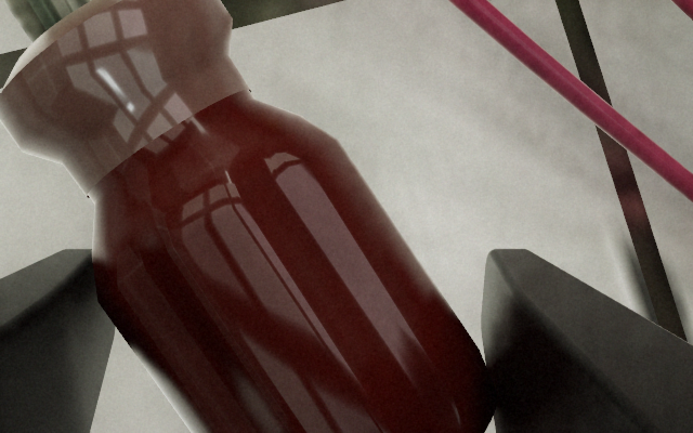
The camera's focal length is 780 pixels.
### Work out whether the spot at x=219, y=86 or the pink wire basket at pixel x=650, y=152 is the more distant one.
The pink wire basket at pixel x=650, y=152 is farther.

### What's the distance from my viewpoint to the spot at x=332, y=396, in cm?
That's 6.7 centimetres.

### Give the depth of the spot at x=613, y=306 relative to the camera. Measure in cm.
6.6 centimetres, roughly.

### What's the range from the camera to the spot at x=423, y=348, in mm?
Looks like 71 millimetres.

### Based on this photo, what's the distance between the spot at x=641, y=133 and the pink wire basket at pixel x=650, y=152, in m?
Just about 0.003 metres.

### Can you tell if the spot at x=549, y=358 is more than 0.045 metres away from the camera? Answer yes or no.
yes

